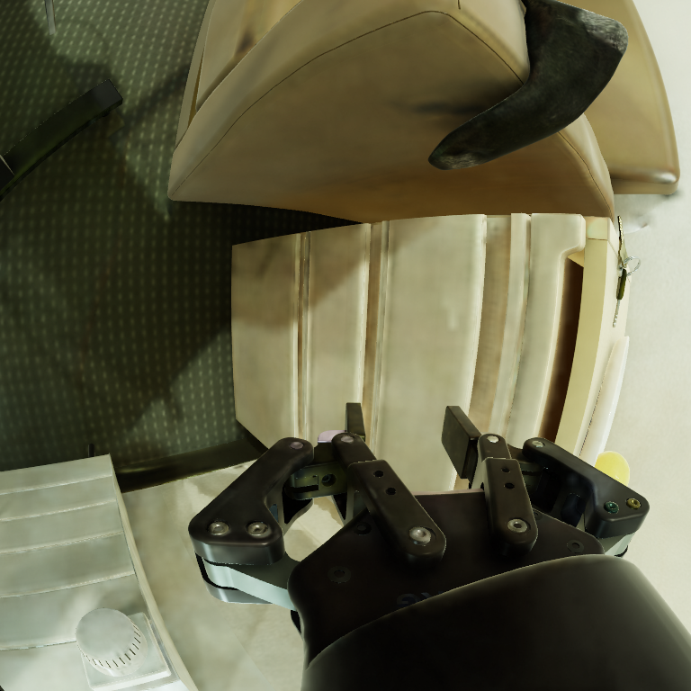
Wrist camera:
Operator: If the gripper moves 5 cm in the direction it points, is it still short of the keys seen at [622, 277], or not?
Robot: Yes
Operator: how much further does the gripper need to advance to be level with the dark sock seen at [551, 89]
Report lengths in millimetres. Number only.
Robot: 26
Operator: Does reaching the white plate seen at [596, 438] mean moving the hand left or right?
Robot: right
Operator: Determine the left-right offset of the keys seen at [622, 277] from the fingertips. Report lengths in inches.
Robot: right by 9.6
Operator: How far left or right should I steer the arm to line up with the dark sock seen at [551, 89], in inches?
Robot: right by 4.1
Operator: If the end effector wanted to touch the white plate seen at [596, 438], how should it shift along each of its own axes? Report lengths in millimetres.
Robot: right by 193, then down by 58, then forward by 56
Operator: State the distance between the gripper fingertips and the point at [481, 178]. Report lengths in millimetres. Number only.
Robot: 357
